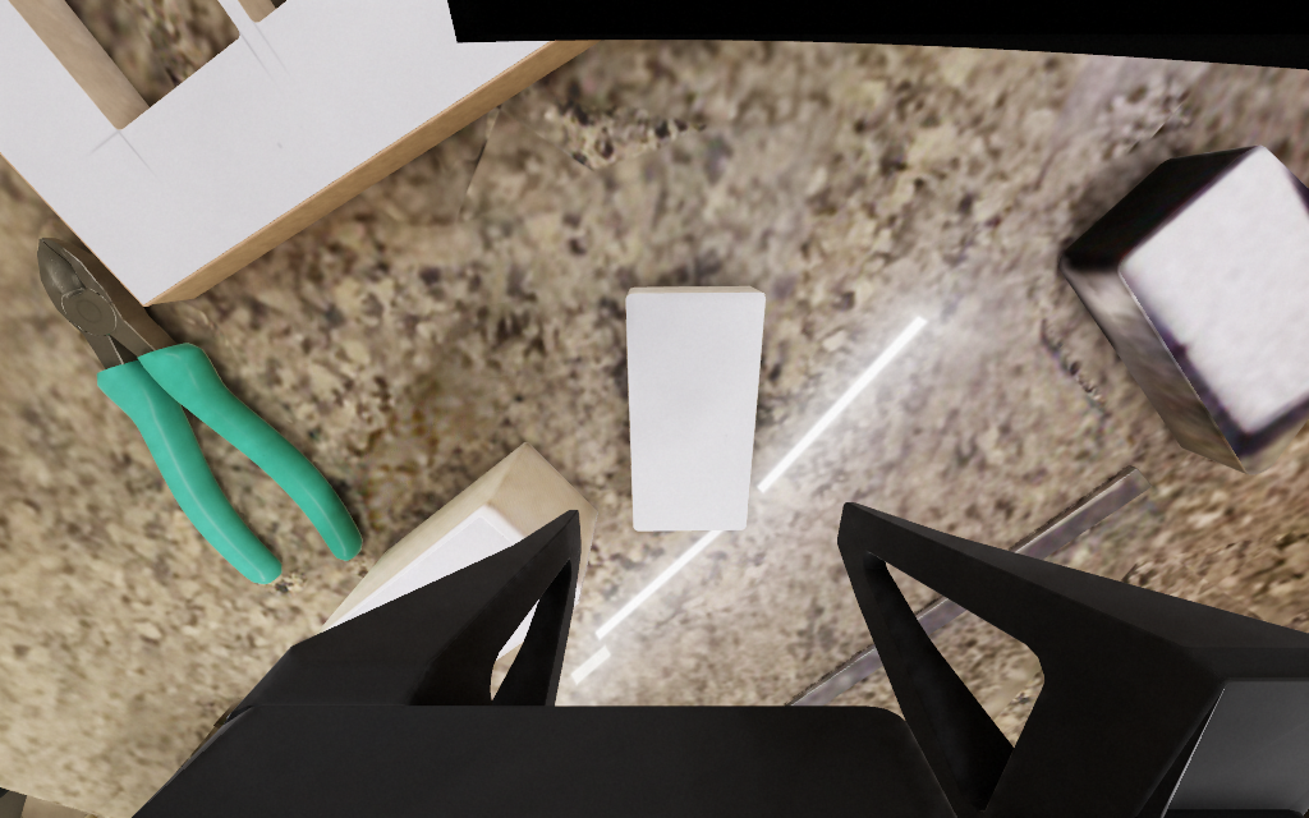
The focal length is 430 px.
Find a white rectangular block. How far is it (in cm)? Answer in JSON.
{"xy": [694, 449], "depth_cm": 17.2}
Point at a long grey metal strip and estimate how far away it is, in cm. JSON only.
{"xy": [1129, 490], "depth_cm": 19.8}
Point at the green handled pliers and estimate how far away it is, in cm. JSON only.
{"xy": [125, 331], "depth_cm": 16.1}
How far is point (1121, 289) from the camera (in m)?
0.147
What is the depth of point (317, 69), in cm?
12.6
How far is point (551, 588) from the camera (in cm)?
10.8
